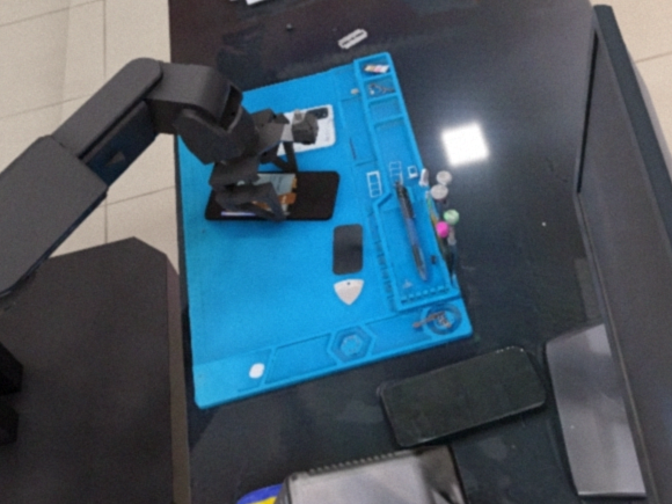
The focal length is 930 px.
[INFO] the blue silicone repair mat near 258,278 depth: 108.0 centimetres.
[INFO] lens-to-black smartphone near 414,421 distance: 93.1 centimetres.
[INFO] the black smartphone near 414,421 overall length: 15.5 centimetres.
[INFO] Distance (the black smartphone near 414,421, the blue silicone repair mat near 258,278): 26.3 centimetres.
[INFO] required jaw opening for the black smartphone near 414,421: 7.4 centimetres.
